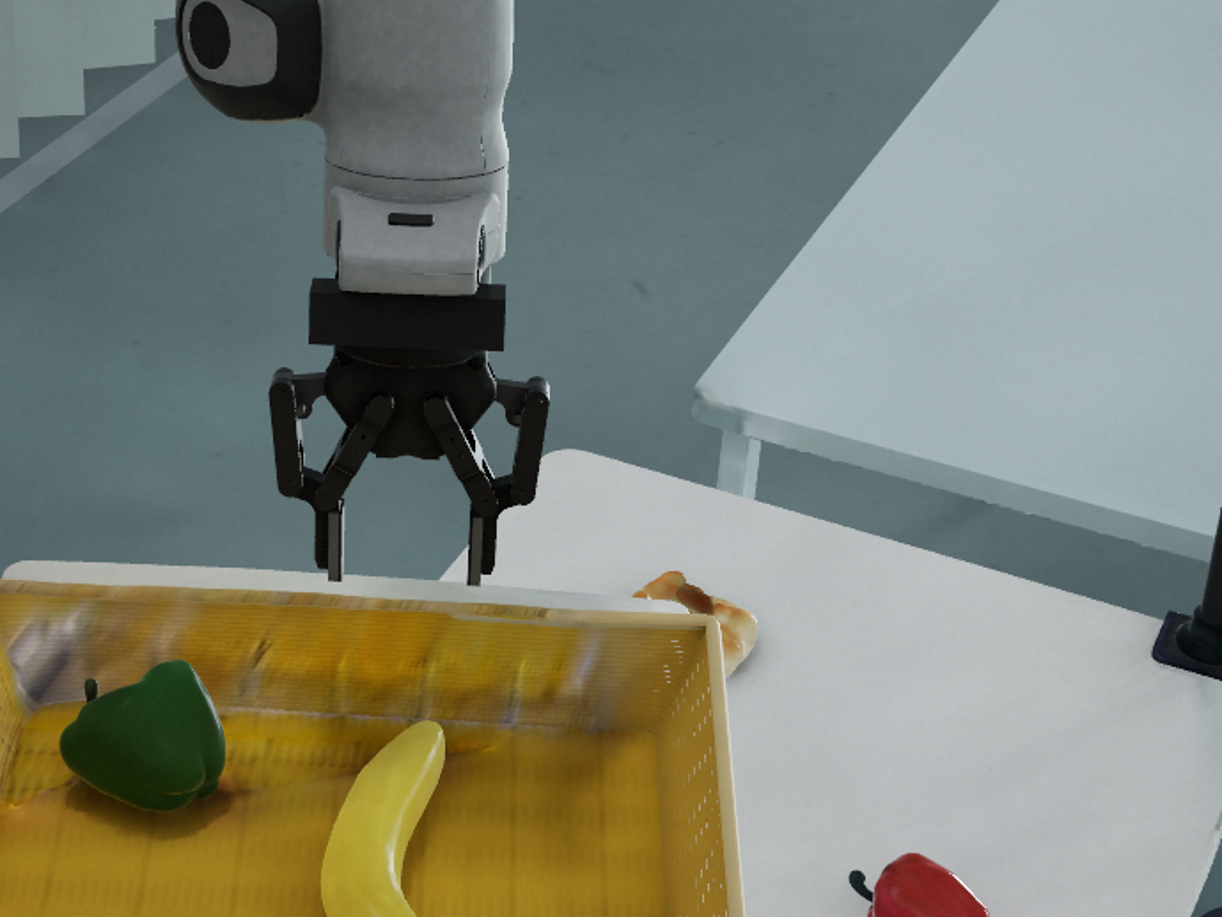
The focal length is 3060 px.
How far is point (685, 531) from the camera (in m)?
2.374
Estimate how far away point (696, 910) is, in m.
1.447
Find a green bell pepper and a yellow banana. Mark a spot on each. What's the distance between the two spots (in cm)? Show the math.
Green bell pepper: at (121, 735), depth ≈ 148.9 cm
Yellow banana: at (401, 775), depth ≈ 149.9 cm
Gap in the image plane ≈ 13.8 cm
Depth gap = 149.9 - 148.9 = 1.0 cm
Total distance = √(gap in the image plane² + depth gap²) = √(13.8² + 1.0²) = 13.8 cm
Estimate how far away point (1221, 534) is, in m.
2.216
